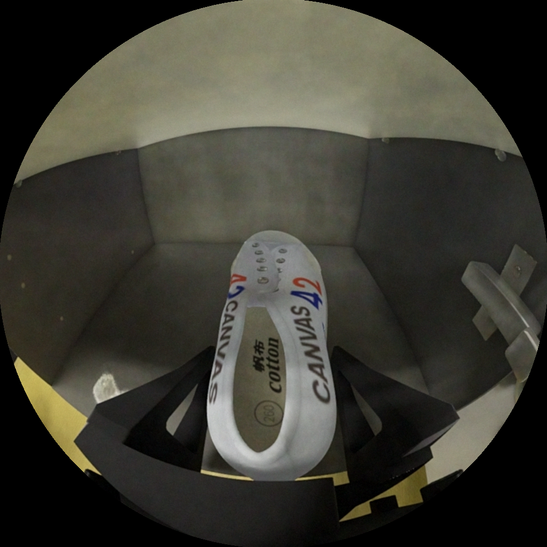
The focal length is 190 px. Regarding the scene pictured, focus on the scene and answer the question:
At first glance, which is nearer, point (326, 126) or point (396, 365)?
point (396, 365)

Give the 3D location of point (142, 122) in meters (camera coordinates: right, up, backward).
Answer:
(-0.104, 0.120, -0.090)

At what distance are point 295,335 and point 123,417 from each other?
83mm

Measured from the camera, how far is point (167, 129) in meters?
0.14

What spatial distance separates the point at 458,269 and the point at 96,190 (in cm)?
38.6

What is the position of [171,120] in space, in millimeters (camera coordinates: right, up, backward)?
(-90, 136, -112)

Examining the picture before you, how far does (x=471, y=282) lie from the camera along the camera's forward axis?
0.06 metres

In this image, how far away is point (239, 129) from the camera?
210 mm

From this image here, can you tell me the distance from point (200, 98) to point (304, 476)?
244 millimetres

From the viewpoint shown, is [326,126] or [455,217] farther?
[326,126]

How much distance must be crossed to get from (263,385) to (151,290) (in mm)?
190

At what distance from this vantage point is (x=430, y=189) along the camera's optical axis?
115 millimetres

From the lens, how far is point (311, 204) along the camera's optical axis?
0.27 meters

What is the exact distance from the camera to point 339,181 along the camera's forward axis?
0.25m

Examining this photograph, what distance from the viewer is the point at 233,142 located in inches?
8.73

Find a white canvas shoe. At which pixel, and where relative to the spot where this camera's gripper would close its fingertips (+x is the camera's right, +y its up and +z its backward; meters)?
(271, 361), offset (-0.002, -0.010, -0.012)

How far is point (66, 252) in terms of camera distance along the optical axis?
11.9cm

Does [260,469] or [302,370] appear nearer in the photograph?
[260,469]
